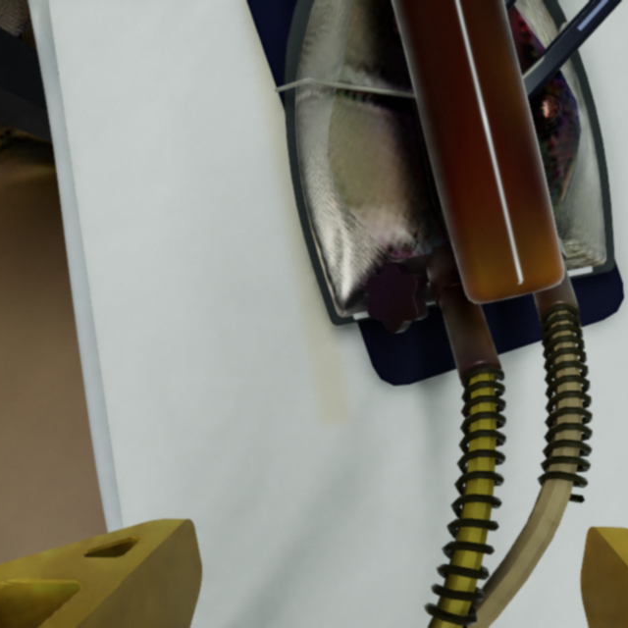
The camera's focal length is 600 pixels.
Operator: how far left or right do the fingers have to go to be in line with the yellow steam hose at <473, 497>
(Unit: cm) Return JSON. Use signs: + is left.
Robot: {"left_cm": -2.1}
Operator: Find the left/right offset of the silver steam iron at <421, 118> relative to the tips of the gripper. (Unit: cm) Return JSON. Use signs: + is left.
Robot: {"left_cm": -0.7}
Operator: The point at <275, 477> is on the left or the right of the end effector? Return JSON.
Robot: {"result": "left"}
